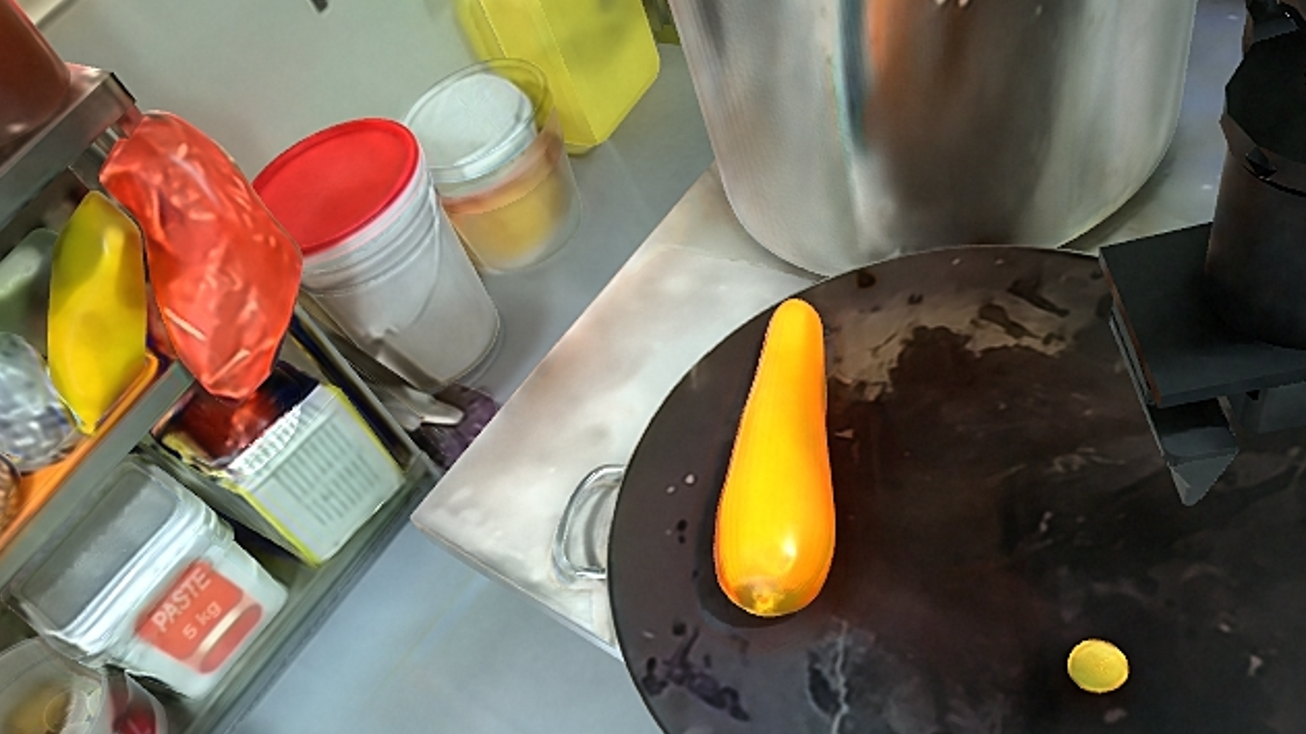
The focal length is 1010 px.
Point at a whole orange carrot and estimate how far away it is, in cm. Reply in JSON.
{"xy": [757, 560], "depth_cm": 45.9}
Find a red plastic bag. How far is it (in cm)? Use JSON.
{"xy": [237, 332], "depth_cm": 116.8}
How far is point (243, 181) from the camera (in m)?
1.13
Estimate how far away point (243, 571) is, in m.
1.42
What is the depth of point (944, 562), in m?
0.48
